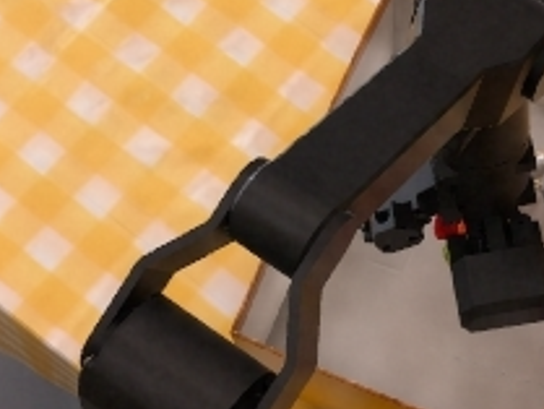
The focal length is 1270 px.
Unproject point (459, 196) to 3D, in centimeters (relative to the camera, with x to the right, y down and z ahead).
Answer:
(11.4, -0.5, 76.9)

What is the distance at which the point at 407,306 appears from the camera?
0.920 metres

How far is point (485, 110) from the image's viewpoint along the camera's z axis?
62.7 centimetres

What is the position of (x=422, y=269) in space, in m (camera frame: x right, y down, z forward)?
(0.111, 0.048, 0.930)

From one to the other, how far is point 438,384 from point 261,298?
14.6cm

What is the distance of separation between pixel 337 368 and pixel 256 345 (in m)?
0.118

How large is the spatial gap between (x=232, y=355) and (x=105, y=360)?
0.052 meters

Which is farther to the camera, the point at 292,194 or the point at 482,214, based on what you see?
the point at 482,214

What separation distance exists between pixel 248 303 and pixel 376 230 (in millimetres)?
113

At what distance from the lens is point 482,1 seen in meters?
0.631

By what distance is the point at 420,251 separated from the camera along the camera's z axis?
935 millimetres

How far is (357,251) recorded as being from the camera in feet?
3.086

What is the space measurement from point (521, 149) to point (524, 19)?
0.123m

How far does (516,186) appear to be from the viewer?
2.499 feet

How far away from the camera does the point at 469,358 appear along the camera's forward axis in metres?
0.901

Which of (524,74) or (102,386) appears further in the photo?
(524,74)

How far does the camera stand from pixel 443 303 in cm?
91.8

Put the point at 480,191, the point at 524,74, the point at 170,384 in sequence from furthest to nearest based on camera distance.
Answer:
the point at 480,191, the point at 524,74, the point at 170,384

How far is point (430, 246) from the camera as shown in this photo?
3.071ft

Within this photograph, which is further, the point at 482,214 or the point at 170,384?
the point at 482,214

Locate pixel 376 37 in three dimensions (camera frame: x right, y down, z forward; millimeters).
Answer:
(75, -120, 918)

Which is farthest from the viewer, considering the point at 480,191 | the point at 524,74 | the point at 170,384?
the point at 480,191

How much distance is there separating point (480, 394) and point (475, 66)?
352 mm
